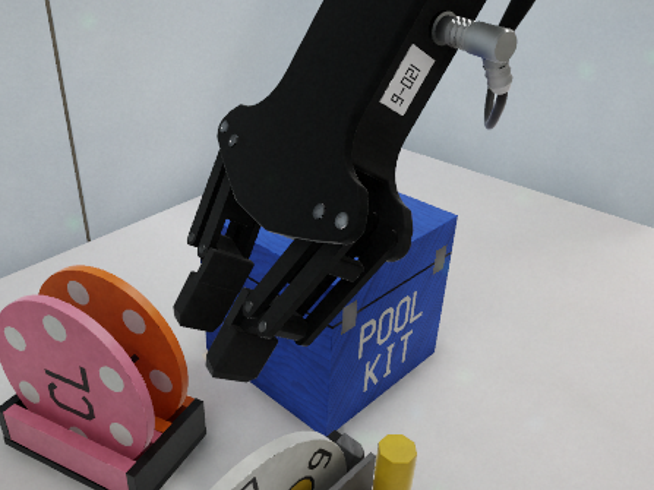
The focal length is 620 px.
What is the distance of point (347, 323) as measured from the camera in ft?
1.112

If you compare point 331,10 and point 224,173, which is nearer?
point 331,10

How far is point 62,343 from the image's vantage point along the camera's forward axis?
0.302 m

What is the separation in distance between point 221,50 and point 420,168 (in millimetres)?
274

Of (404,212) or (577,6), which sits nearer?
(404,212)

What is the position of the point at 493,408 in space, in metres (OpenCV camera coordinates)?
(0.108, 0.106, 0.402)

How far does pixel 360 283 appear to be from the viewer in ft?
0.594

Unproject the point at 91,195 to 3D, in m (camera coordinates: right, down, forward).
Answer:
(-0.214, -0.045, 0.551)

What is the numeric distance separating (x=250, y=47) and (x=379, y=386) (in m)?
0.404

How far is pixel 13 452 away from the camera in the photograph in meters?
0.351

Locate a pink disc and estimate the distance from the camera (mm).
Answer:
[81,360], 301 mm

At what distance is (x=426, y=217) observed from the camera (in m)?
0.387

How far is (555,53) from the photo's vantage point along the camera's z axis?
64.1 cm

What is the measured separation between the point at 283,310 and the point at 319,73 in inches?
2.90

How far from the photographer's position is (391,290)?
36.2 cm

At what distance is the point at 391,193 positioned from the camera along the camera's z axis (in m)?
0.183

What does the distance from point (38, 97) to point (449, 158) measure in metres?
0.475

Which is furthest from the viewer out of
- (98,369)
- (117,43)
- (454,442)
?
(117,43)
